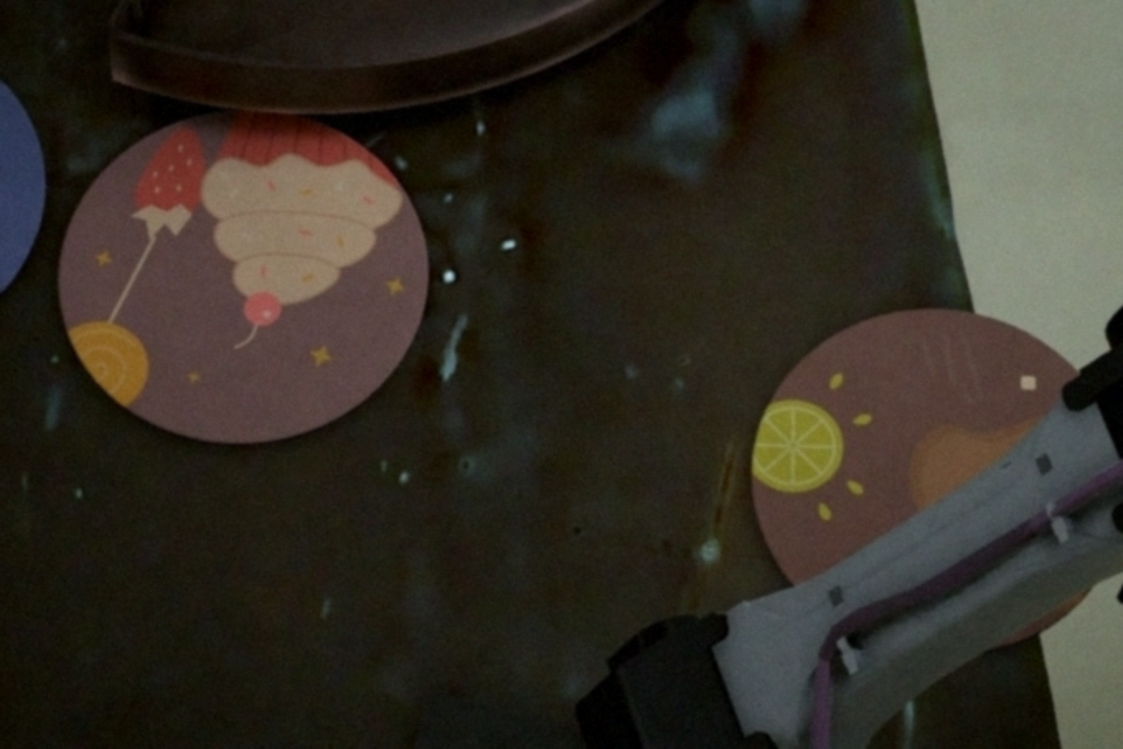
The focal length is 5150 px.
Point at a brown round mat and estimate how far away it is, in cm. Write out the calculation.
Location: (203, 218)
Endpoints: (58, 277), (428, 277)
Apparent size = 428 - 58 = 370 px
True size: about 16.0 cm
Depth = focal length * true size / apparent size = 5150 * 16.0 / 370 = 222.7 cm
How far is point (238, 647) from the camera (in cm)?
214.9
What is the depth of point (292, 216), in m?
2.24
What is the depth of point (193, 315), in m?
2.21
